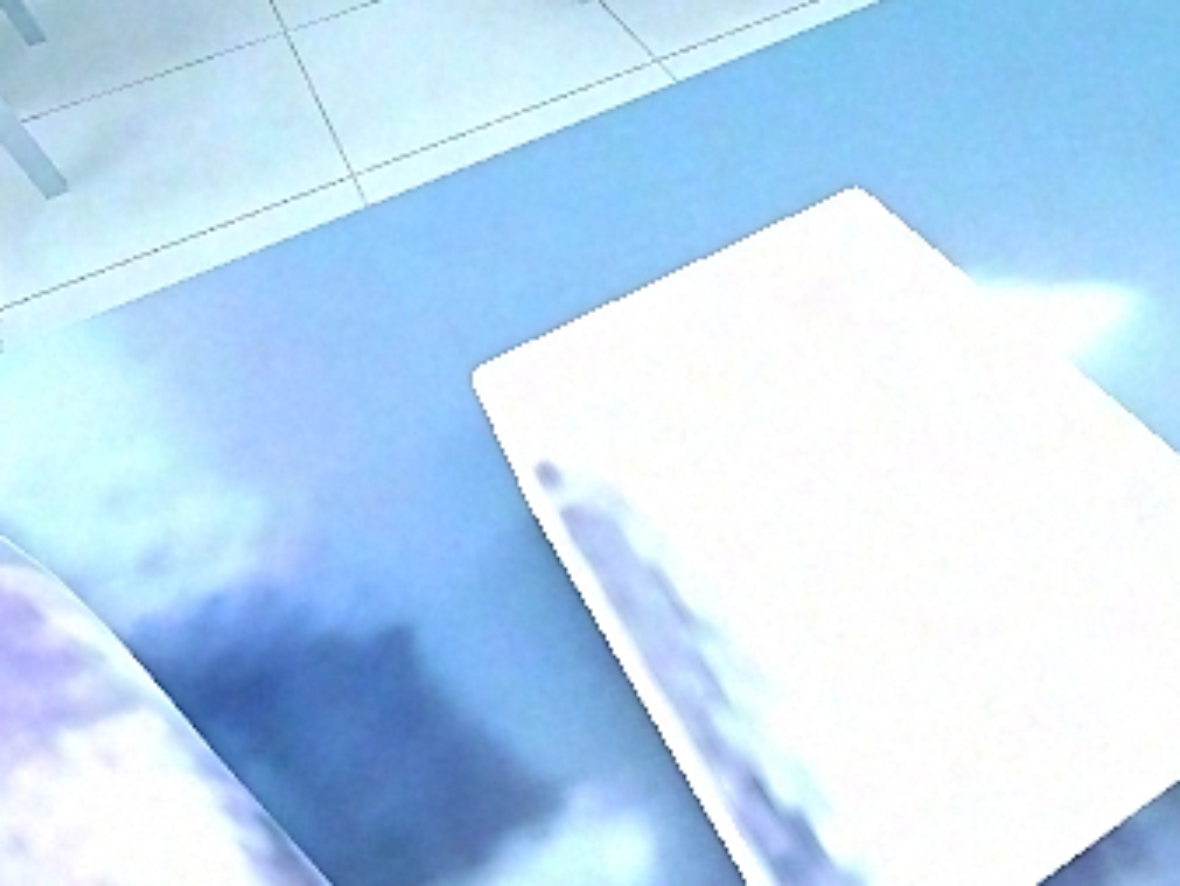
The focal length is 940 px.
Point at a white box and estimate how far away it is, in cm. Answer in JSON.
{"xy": [957, 667], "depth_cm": 17.0}
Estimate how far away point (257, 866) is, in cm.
18.5
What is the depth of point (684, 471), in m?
0.203
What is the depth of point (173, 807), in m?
0.190
